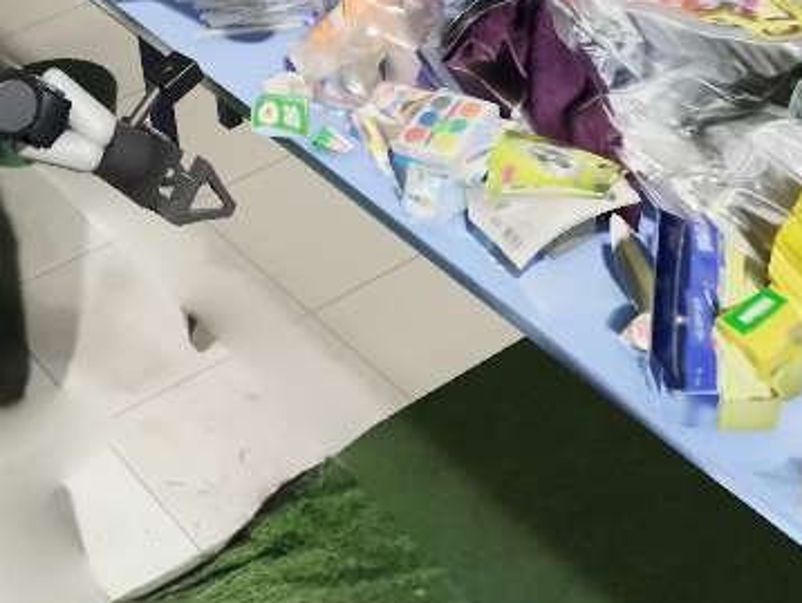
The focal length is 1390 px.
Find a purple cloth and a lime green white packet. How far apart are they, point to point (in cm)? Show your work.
Purple cloth: pixel (525, 81), depth ≈ 145.7 cm
Lime green white packet: pixel (543, 180), depth ≈ 135.7 cm
Offset in the image plane ≈ 12.2 cm
Depth offset = 145.7 − 135.7 = 10.0 cm
Distance = √(offset in the image plane² + depth offset²) = √(12.2² + 10.0²) = 15.8 cm
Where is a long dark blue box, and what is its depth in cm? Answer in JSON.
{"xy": [682, 310], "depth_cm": 124.8}
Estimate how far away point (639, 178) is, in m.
1.355
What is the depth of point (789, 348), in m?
1.187
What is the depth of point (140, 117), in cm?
130.7
